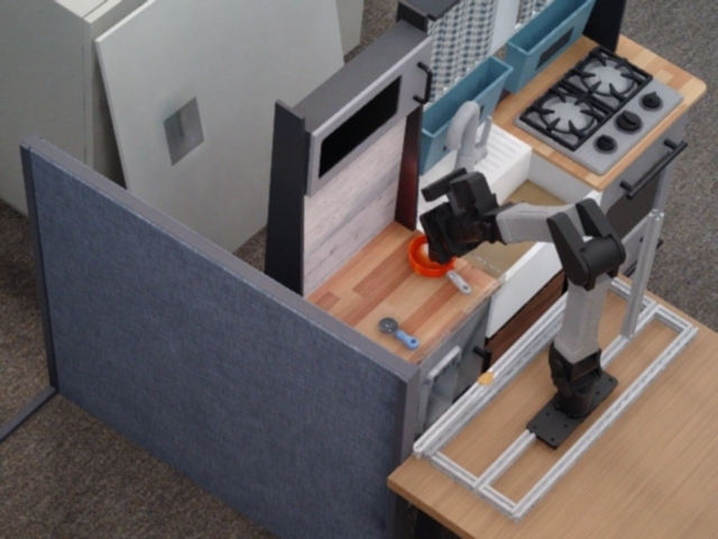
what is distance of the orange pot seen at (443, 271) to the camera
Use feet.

14 ft

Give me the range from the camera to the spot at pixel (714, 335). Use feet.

14 ft

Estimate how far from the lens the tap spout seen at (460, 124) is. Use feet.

14 ft

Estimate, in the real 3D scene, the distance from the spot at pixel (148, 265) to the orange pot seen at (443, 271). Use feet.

2 ft

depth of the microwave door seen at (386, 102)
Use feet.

14 ft

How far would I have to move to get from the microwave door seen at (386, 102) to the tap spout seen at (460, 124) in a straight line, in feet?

1 ft

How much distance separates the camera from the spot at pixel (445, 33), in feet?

14 ft

